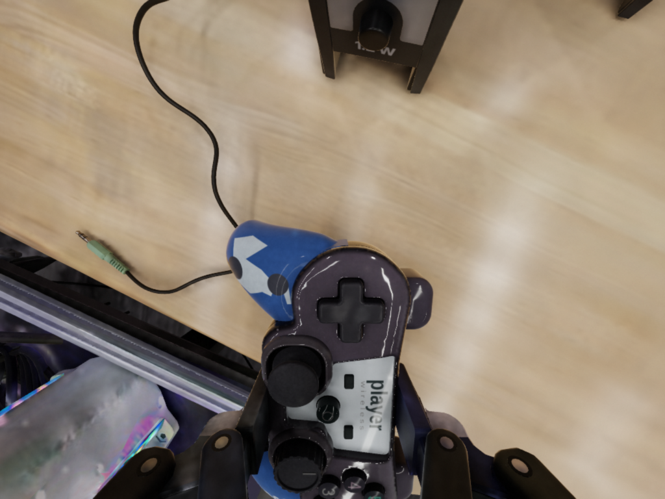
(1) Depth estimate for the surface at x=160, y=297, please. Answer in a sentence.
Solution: From the viewpoint of this photo, the surface at x=160, y=297 is 20.7cm away.
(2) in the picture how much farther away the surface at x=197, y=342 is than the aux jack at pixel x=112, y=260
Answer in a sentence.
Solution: The camera's distance to the surface at x=197, y=342 is greater than its distance to the aux jack at pixel x=112, y=260 by 29.6cm.
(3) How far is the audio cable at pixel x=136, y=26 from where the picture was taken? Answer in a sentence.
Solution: In camera coordinates, the audio cable at pixel x=136, y=26 has a depth of 13.9cm.
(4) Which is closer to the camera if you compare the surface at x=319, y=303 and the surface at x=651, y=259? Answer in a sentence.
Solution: Of the surface at x=319, y=303 and the surface at x=651, y=259, nearest the camera position is the surface at x=319, y=303.
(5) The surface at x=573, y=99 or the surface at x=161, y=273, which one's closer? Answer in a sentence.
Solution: When the surface at x=161, y=273 and the surface at x=573, y=99 are compared by distance to the camera, the closer is the surface at x=573, y=99.
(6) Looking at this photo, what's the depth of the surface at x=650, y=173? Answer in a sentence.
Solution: The image puts the surface at x=650, y=173 at a depth of 15.5cm.
